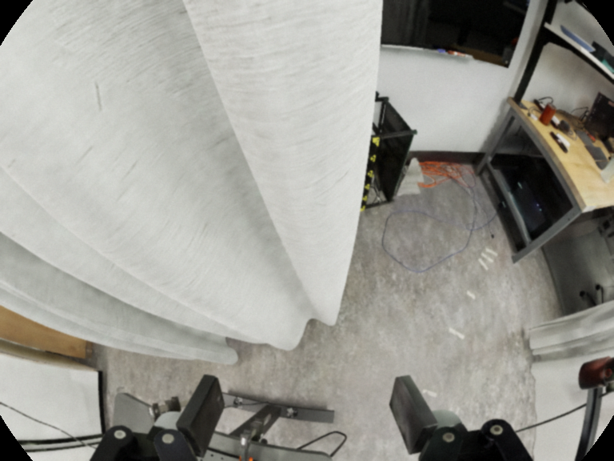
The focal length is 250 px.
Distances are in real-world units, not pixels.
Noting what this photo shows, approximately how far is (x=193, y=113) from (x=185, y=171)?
5.9 centimetres

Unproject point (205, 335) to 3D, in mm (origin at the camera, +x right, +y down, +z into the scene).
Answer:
(-485, 501, 1034)

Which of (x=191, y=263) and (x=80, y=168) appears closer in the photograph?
(x=80, y=168)

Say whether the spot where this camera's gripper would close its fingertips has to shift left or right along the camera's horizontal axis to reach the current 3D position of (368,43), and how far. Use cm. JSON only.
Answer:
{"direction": "right", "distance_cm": 3.0}

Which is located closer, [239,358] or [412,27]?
[412,27]

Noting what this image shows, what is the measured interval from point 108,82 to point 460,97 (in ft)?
5.80

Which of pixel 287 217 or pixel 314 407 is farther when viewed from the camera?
pixel 314 407

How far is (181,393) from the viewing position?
1136 millimetres

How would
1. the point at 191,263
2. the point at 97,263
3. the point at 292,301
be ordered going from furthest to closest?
the point at 292,301 → the point at 97,263 → the point at 191,263

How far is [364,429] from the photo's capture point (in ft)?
3.31

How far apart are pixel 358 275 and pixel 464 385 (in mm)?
977

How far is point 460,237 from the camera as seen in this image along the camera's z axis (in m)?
1.50

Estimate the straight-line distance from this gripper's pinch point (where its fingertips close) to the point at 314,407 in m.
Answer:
1.32

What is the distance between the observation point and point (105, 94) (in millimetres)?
110

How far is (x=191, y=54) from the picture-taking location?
14.3 centimetres

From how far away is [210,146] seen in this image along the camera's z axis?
225 mm

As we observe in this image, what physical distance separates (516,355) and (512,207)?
1.05 meters

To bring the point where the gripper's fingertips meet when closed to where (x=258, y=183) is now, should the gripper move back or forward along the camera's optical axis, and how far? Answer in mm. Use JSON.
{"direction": "forward", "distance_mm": 47}

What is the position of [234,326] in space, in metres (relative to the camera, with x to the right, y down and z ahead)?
(-0.154, 0.203, 0.482)

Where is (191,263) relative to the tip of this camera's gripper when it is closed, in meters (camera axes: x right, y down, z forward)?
(-0.135, -0.040, 0.151)

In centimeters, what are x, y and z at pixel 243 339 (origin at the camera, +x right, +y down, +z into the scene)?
(-29.1, 50.0, 103.1)

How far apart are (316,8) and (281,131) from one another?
57 millimetres

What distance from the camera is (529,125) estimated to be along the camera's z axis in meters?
1.01

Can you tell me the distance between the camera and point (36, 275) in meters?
0.26

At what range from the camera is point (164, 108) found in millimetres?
164

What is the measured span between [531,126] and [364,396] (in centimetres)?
190.7

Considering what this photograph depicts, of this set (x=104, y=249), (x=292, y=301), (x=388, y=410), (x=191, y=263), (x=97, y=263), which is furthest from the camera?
(x=388, y=410)
